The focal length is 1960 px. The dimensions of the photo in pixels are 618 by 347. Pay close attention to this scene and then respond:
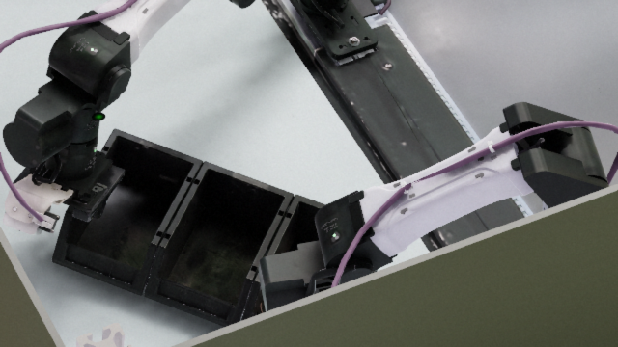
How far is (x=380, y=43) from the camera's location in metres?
2.67

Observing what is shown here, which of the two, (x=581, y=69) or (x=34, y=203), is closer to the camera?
(x=34, y=203)

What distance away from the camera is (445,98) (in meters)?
2.63

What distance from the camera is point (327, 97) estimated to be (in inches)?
103.52

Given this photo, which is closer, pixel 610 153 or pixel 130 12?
pixel 130 12

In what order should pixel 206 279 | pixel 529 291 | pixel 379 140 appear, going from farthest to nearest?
pixel 379 140, pixel 206 279, pixel 529 291

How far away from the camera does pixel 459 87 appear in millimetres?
2641

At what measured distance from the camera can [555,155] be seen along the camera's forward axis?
2017 mm

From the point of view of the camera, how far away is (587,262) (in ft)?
4.69

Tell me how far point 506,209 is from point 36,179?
0.64m

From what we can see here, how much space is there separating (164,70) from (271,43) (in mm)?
155

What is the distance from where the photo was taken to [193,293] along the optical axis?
2.34m

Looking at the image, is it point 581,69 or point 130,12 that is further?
point 581,69

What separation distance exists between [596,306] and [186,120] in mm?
1142

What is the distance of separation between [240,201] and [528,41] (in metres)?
0.52

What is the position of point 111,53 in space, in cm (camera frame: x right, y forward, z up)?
(-21.9, 217.1, 13.3)

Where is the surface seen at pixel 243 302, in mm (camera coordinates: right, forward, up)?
(-78, 2329, -153)

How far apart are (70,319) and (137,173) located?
0.731 feet

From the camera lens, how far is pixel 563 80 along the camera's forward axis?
2669 millimetres

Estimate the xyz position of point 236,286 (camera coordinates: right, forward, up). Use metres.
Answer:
(-0.090, 2.405, -0.139)

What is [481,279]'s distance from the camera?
4.487 ft

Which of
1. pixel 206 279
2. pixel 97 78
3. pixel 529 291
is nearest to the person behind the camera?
pixel 529 291

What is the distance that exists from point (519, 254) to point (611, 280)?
5.39 inches
